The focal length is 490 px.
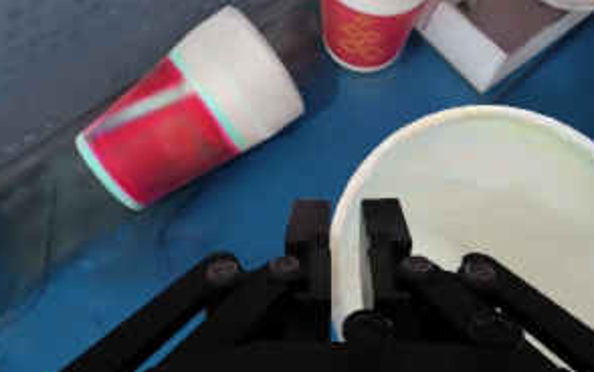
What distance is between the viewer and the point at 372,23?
0.903 ft

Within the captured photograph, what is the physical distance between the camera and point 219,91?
0.25 metres

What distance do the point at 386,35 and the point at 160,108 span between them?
0.14 m

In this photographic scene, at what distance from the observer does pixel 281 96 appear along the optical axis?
26.1 centimetres

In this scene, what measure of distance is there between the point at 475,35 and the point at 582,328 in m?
0.26

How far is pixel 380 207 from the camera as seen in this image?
0.333 feet

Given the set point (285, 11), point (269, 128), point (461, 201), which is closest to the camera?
point (461, 201)

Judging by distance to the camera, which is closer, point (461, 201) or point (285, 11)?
point (461, 201)

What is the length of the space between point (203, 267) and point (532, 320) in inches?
2.05

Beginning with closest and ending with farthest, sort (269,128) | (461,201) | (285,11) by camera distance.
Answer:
(461,201) < (269,128) < (285,11)

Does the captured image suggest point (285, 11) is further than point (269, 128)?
Yes

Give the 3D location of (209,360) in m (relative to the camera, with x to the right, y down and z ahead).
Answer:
(-0.010, 0.021, 0.061)

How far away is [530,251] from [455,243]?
1.37 inches

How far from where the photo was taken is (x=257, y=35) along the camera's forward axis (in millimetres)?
250

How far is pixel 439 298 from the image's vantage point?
0.07 meters

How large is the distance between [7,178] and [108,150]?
8.3 centimetres

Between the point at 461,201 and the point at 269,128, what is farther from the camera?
the point at 269,128

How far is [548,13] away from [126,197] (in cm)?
30.4

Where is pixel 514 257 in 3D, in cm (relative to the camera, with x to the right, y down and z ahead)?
(6.8, 2.2, 15.0)

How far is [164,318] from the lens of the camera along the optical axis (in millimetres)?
74

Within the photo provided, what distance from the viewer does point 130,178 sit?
0.26m

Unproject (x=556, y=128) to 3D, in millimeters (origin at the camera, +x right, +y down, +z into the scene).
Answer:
(56, -12, 102)

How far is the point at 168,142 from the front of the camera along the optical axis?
0.832ft
